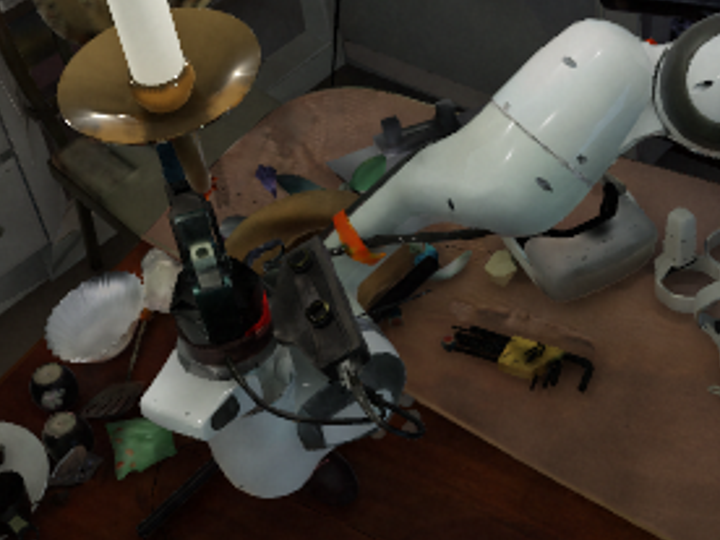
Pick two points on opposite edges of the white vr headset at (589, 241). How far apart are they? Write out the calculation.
True size ≈ 18.0 cm
Edges: (530, 279), (641, 209)
Size in pixels = sqrt((641 - 530)^2 + (279 - 209)^2) = 131 px
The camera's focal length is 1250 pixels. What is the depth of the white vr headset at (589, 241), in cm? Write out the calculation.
Distance from the camera = focal length * true size / size in pixels = 1250 * 18.0 / 131 = 171.8 cm
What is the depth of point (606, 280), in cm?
171.3
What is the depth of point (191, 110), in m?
0.505
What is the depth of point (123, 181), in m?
2.659
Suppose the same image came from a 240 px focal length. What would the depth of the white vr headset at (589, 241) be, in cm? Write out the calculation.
Distance from the camera = focal length * true size / size in pixels = 240 * 18.0 / 131 = 33.0 cm
